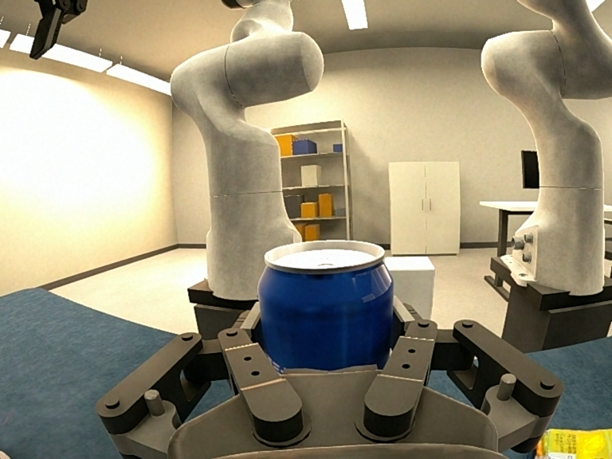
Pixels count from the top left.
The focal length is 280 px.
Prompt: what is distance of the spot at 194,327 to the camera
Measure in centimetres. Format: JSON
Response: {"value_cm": 177.3}

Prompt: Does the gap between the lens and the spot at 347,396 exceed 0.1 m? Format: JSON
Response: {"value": false}

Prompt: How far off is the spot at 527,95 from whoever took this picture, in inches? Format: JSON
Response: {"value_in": 10.6}

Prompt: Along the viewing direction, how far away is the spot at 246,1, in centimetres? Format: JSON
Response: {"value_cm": 46.9}

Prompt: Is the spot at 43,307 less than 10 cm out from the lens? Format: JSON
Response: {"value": false}

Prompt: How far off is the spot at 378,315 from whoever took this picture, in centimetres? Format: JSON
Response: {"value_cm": 10.6}

